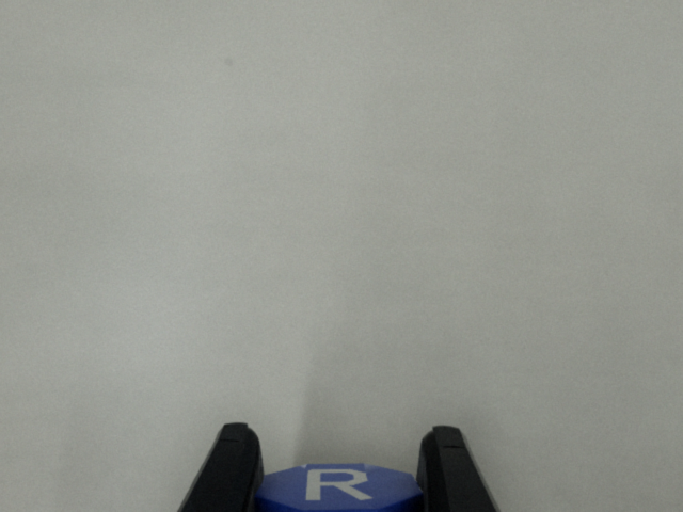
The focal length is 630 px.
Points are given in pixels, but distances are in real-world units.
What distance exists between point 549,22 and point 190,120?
0.269ft

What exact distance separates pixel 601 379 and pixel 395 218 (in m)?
0.054

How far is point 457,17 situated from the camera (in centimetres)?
14.0

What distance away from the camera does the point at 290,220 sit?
0.437 feet

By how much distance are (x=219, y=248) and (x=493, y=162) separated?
0.061 metres

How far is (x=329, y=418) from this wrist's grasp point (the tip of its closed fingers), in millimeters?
35

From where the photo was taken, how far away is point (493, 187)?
13.5cm

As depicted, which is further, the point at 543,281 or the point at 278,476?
the point at 543,281

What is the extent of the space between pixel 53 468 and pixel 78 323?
2.9cm

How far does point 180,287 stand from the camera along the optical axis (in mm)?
131

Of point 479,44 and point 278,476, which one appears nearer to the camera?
point 278,476

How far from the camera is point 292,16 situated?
0.455ft

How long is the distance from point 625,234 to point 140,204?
10.4 cm

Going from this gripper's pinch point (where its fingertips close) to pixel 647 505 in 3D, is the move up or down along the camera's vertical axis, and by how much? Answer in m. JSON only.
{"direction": "down", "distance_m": 0.018}

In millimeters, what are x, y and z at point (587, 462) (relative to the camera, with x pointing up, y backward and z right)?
(-42, -128, 50)

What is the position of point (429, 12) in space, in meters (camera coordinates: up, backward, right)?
(0.054, -0.140, 0.020)

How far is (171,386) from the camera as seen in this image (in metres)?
0.128

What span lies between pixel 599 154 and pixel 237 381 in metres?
0.091

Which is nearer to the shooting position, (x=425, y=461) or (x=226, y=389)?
(x=425, y=461)

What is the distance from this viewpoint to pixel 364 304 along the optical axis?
0.131m

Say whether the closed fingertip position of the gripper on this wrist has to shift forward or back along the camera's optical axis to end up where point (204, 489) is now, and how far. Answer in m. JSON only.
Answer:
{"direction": "back", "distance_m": 0.017}

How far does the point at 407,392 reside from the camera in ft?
0.424

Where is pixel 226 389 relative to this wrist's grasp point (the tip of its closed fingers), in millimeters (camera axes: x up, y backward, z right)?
(5, -35, -23)

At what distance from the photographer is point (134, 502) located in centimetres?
12.5

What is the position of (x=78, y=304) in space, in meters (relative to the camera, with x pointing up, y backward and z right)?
(-0.010, -0.130, -0.054)
